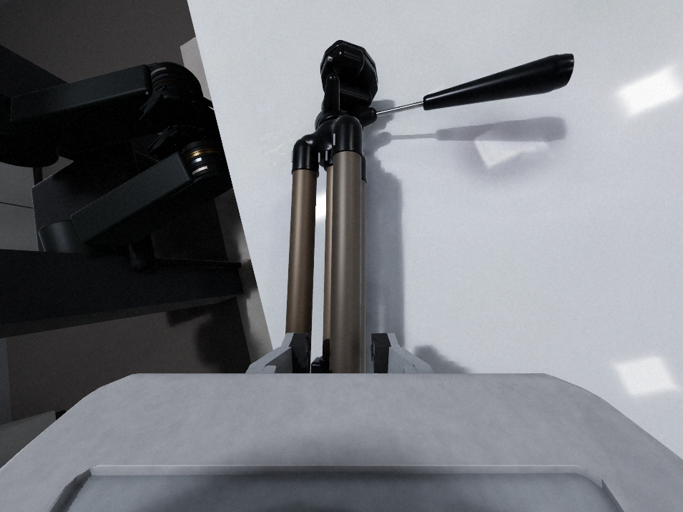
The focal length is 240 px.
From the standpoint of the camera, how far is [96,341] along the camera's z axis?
1.229 metres

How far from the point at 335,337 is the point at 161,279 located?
763 millimetres

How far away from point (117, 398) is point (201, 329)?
1.155 metres

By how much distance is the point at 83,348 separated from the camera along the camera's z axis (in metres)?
1.249

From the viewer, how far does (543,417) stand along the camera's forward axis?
0.272ft

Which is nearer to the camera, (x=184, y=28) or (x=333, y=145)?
(x=333, y=145)

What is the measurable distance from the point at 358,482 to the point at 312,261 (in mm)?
139

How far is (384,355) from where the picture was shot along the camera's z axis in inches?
5.43

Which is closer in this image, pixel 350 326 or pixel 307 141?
pixel 350 326

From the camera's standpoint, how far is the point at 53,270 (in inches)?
19.39

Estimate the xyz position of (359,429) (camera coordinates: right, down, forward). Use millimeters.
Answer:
(6, 57, 79)

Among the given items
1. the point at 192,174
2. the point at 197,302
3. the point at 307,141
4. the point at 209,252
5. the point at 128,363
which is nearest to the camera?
the point at 307,141

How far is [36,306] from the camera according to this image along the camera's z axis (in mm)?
454

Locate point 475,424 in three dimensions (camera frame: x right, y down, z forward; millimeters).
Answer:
(45, 56, 81)

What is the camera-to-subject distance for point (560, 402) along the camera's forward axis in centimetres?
8.9

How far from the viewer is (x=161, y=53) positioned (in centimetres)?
125.8

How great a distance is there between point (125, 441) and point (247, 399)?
0.036 meters

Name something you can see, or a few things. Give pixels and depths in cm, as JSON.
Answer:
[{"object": "tripod", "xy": [545, 76], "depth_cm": 15.3}]
